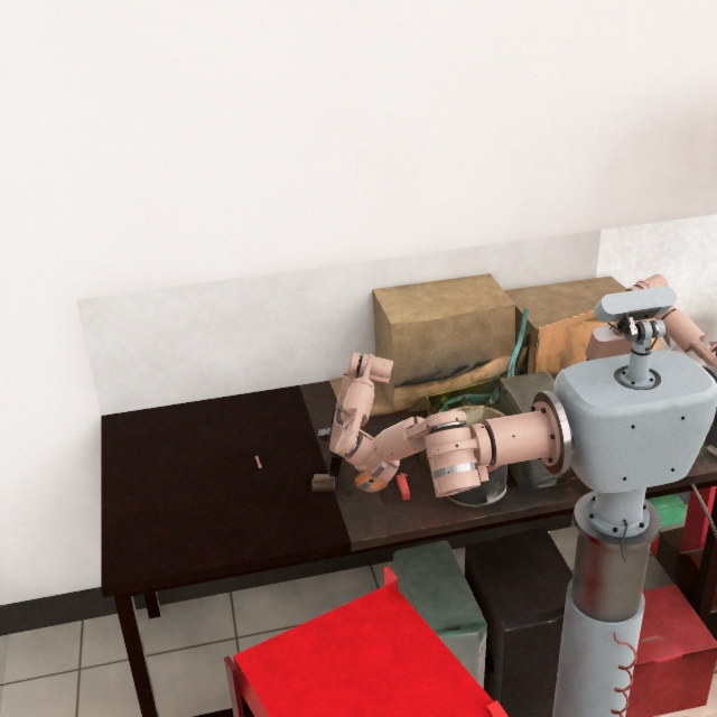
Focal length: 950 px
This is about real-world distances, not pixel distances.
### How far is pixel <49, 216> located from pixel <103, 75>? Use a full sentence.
A straight line from pixel <49, 216> to pixel <103, 75> would be 0.41 m long.

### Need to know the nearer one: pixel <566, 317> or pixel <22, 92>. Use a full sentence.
Measured from the camera, the closer of pixel <566, 317> and pixel <22, 92> is pixel <22, 92>.

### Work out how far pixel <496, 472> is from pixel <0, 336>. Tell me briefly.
The estimated distance from pixel <0, 336> to pixel <496, 472> is 1.44 m.

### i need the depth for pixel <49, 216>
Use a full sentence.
From where the picture was taken, pixel <49, 216> is about 2.54 m away.

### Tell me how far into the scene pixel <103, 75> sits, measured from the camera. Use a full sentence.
From the viewpoint of this photo, pixel <103, 75> is 2.39 m away.

